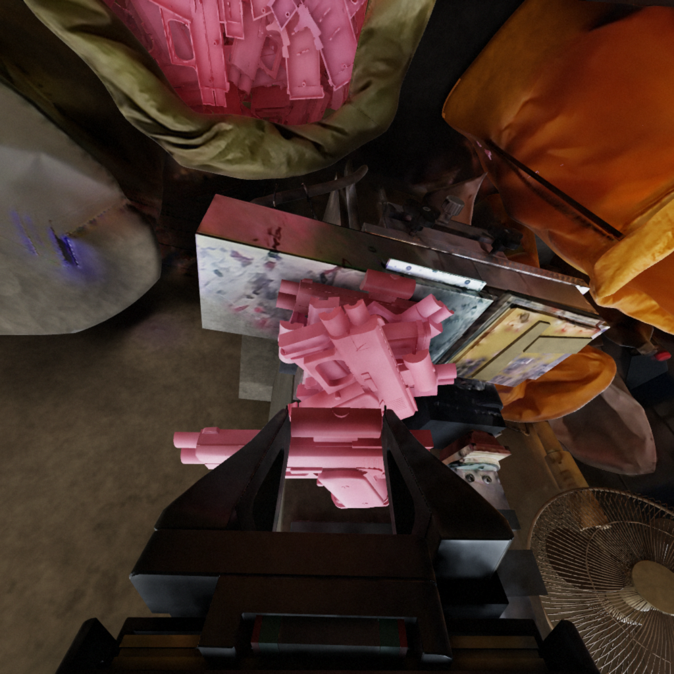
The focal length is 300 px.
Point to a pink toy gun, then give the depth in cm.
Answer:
[423, 311], 24.9 cm

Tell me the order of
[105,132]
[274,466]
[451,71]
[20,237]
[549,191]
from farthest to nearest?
[451,71] > [549,191] > [105,132] > [20,237] > [274,466]

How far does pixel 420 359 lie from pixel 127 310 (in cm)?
121.9

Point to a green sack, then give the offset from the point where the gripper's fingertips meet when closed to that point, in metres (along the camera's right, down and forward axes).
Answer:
[379, 94], offset (0.050, -0.322, 0.197)

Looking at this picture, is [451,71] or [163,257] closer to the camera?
[451,71]

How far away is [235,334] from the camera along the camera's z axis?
3.849ft

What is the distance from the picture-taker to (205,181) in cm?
105.0

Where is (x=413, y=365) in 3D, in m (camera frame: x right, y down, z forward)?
(0.058, 0.022, 0.228)

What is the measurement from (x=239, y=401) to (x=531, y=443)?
1176 mm

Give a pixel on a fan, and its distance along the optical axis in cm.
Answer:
(591, 570), 71.1 cm

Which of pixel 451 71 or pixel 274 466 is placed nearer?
pixel 274 466

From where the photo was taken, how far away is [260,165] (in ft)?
1.271

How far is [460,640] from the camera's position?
6.1cm

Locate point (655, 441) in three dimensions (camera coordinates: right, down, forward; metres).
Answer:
(1.210, 0.396, 1.142)

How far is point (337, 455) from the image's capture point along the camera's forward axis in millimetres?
163

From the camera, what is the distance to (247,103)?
67.9 centimetres

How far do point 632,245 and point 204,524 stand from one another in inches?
24.76

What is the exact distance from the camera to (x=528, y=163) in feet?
2.463

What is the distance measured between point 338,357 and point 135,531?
83.9 centimetres

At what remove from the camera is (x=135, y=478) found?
2.604 feet
